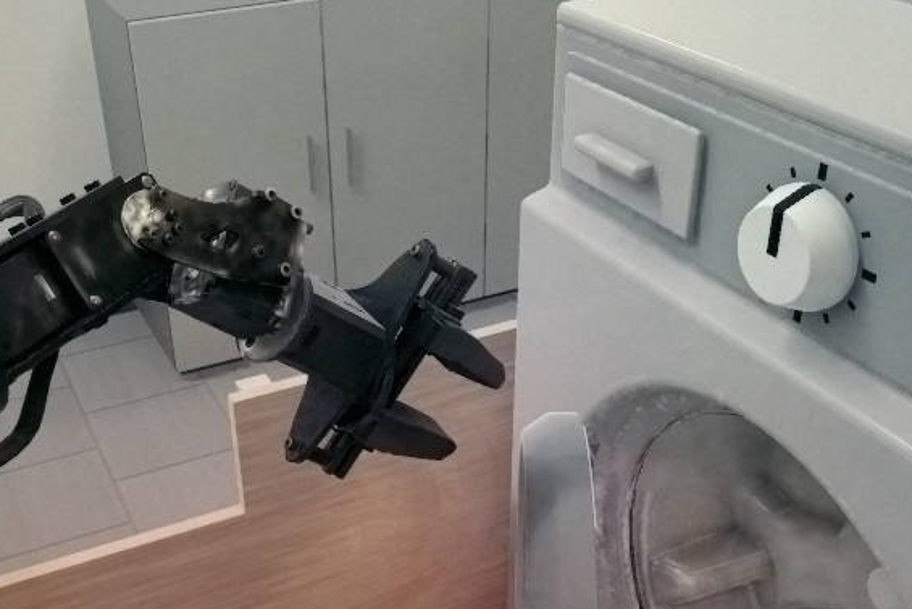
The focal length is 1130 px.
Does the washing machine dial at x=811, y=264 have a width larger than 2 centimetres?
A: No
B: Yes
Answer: B
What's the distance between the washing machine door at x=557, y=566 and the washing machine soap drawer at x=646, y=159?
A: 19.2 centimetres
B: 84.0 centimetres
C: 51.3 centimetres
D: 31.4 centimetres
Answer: A
